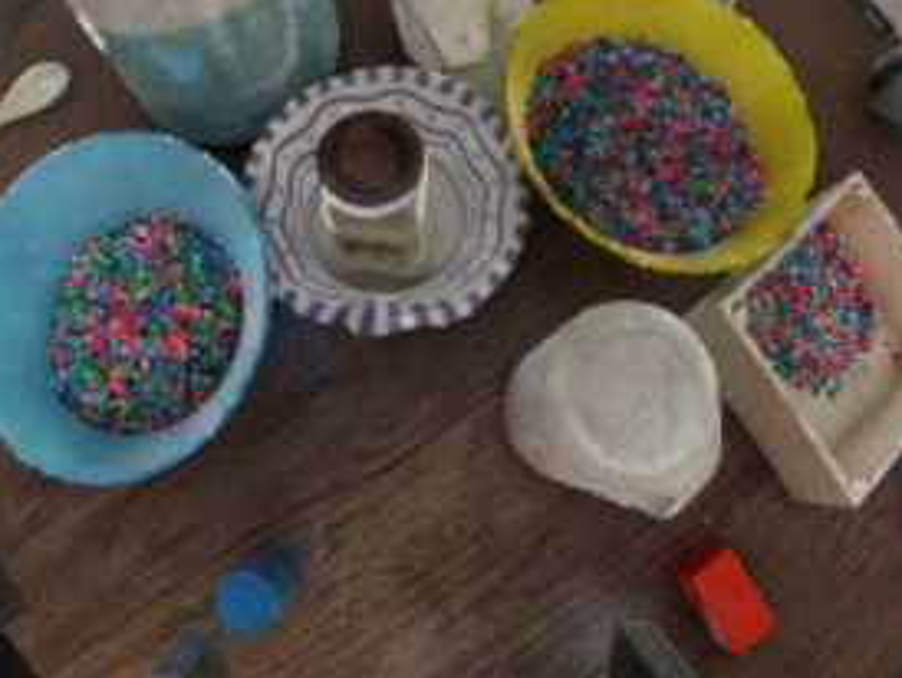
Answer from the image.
[request] Compute the distance between the fingertips and the jar seen at (x=380, y=245).
A. 126.8 centimeters
B. 21.5 centimeters
C. 38.8 centimeters
D. 70.2 centimeters
[reply] B
[request] my fingertips and the yellow bowl seen at (x=699, y=159), less than 80 centimeters apart?
A. No
B. Yes
[reply] B
[request] Quick one: lateral offset from the jaws to the cream utensil seen at (x=51, y=83)?
A. left 24.2 centimeters
B. right 24.2 centimeters
[reply] A
[request] If the hand keeps moving straight where it points, how far until the fingertips are level with the wooden box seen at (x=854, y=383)?
A. 46.1 centimeters
B. 90.2 centimeters
C. 23.5 centimeters
[reply] C
[request] To grab the blue bowl seen at (x=87, y=251), do I steer left or right?
A. right
B. left
[reply] B
